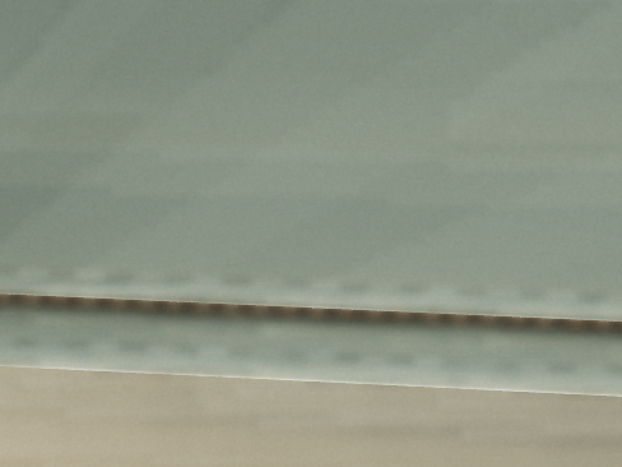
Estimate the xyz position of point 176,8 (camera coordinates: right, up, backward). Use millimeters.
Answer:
(-18, 30, -398)

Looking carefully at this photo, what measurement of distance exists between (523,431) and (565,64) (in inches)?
4.08

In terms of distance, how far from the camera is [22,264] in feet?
1.336

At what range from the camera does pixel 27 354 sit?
409mm

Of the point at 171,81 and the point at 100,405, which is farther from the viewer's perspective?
the point at 100,405

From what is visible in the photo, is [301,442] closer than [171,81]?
No

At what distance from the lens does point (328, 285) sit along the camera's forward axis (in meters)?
0.401

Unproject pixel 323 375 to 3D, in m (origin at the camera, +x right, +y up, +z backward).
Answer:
(0.002, -0.019, -0.403)

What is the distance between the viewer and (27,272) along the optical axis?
16.03 inches

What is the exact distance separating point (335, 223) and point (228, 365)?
2.4 centimetres

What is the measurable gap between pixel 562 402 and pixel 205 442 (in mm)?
58

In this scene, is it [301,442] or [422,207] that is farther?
[301,442]

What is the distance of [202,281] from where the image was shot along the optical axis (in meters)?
0.403

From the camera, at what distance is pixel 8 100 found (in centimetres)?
40.4

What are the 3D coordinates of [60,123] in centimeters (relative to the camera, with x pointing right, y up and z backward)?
(-3.3, 1.5, -40.3)

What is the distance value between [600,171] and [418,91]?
0.085 ft

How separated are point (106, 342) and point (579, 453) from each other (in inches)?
4.02

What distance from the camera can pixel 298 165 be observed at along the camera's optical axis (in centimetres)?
39.9

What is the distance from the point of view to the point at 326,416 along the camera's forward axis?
0.485m

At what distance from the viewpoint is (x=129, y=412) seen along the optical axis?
490mm

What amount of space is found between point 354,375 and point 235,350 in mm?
16
